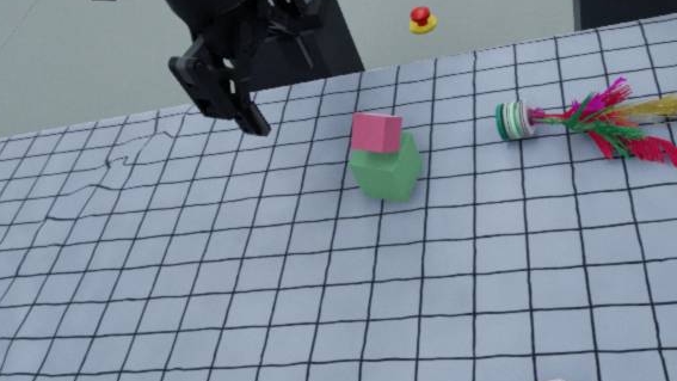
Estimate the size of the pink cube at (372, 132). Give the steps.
Real size: about 4.7 cm
Opposite edges: (352, 130), (401, 135)
Apparent size = sqrt((401 - 352)^2 + (135 - 130)^2) = 49 px
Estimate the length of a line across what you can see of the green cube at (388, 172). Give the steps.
Real size: about 6.9 cm
Opposite edges: (358, 185), (421, 160)
Apparent size = sqrt((421 - 358)^2 + (185 - 160)^2) = 68 px
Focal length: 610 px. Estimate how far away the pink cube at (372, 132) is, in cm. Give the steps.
Depth = focal length * real size / apparent size = 610 * 4.7 / 49 = 58.5 cm
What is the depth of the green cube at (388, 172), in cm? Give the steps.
Depth = focal length * real size / apparent size = 610 * 6.9 / 68 = 61.9 cm
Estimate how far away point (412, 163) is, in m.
0.611
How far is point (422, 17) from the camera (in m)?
1.274
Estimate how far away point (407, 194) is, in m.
0.611
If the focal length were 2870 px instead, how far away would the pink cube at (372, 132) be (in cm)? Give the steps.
Depth = focal length * real size / apparent size = 2870 * 4.7 / 49 = 275.3 cm
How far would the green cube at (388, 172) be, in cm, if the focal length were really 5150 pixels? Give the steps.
Depth = focal length * real size / apparent size = 5150 * 6.9 / 68 = 522.6 cm
